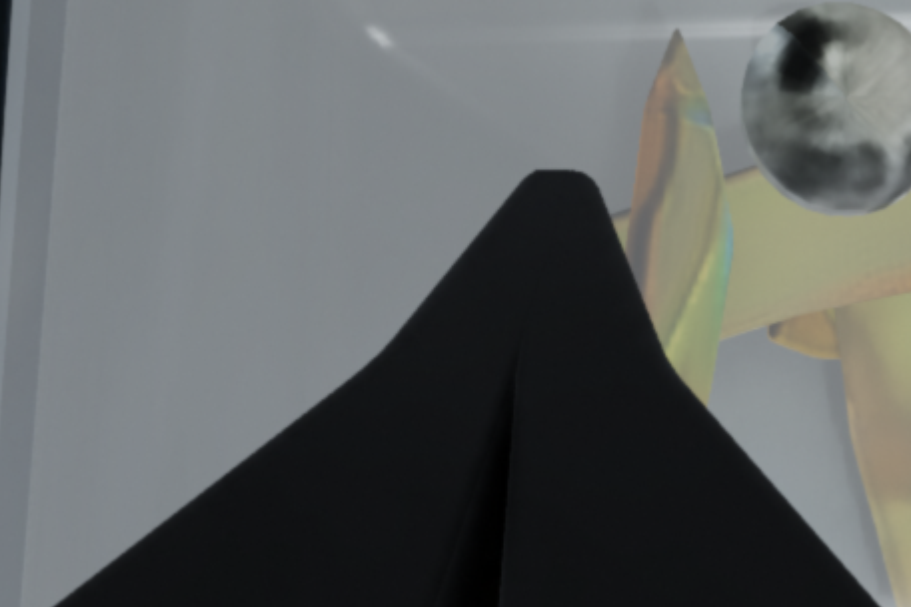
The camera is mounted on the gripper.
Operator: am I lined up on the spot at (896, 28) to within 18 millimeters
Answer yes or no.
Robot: no
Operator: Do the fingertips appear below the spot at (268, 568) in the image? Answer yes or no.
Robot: no
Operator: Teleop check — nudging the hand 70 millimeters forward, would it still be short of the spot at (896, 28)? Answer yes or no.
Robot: no
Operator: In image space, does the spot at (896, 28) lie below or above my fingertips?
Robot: above
